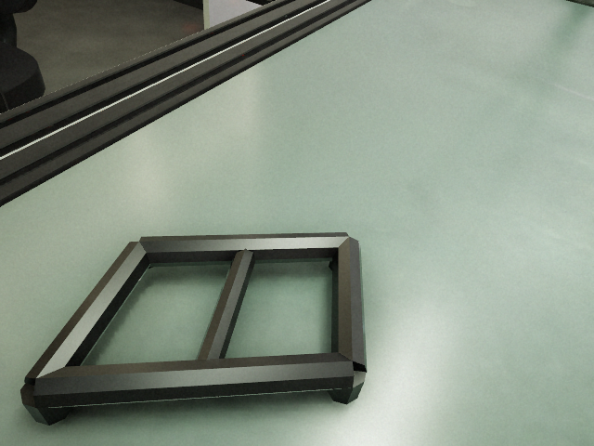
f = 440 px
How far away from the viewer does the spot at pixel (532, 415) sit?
Approximately 205 mm.
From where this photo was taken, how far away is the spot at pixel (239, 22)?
Depth: 523 mm.
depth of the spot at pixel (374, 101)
409 mm or so.
